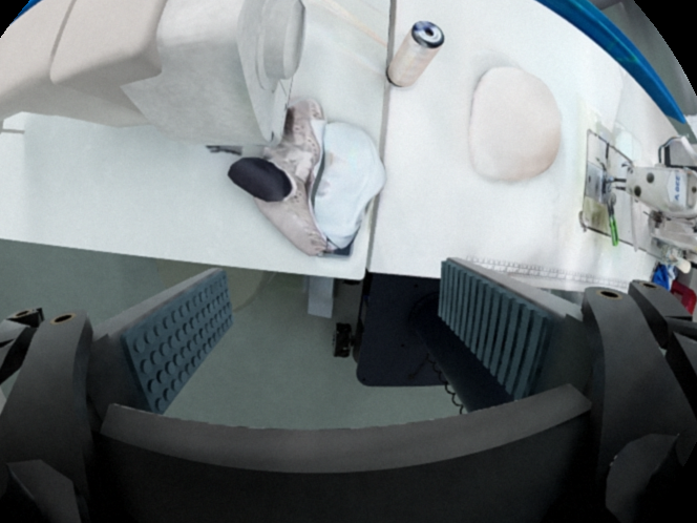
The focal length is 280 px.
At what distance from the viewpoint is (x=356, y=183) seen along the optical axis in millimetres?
296

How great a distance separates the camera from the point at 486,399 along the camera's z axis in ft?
1.48

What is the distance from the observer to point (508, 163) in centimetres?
32.6

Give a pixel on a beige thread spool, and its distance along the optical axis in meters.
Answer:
[401, 70], 0.259 meters

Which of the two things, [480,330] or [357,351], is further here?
[357,351]

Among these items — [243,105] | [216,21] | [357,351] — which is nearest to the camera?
[216,21]

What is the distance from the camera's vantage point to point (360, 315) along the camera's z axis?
1.02m

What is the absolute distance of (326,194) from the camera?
302mm

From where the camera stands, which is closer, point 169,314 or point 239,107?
point 169,314

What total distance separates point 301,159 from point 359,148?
64 mm

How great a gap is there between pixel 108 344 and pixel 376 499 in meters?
0.05

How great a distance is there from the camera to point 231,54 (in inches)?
4.46

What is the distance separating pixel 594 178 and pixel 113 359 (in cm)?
62.6

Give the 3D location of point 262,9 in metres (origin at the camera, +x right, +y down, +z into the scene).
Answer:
(-0.050, -0.157, 0.117)

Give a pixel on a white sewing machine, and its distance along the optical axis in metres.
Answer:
[634, 185], 0.279 metres

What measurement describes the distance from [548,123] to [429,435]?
452 mm

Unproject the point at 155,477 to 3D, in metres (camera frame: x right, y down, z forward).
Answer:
(-0.015, 0.017, 0.013)

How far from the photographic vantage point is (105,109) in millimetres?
178

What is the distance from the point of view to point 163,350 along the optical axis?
0.05m
